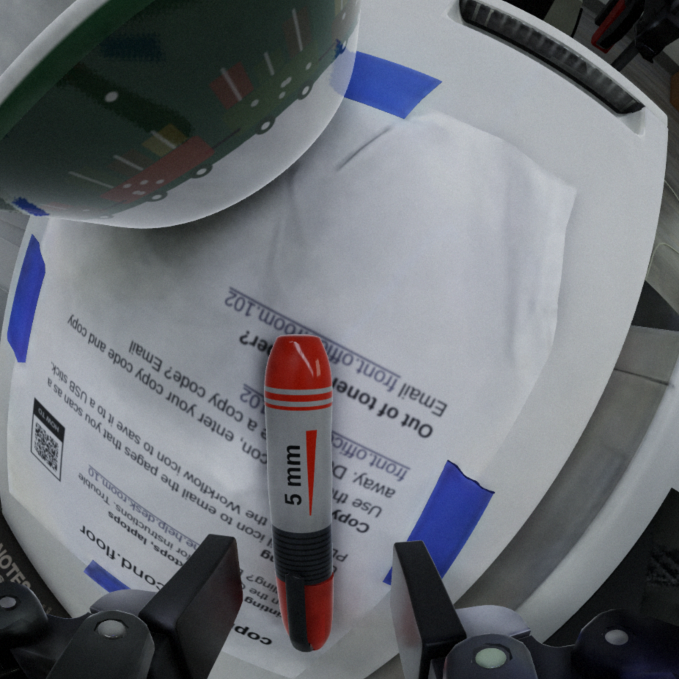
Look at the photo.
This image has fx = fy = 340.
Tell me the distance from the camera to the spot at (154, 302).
Estimated at 10.9 cm.
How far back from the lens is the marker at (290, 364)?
Somewhere near 9.2 cm.
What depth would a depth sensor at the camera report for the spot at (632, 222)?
About 9.3 cm.
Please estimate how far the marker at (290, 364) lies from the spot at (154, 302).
~6.0 cm
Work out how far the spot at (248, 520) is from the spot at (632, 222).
Somewhere around 19.3 cm.
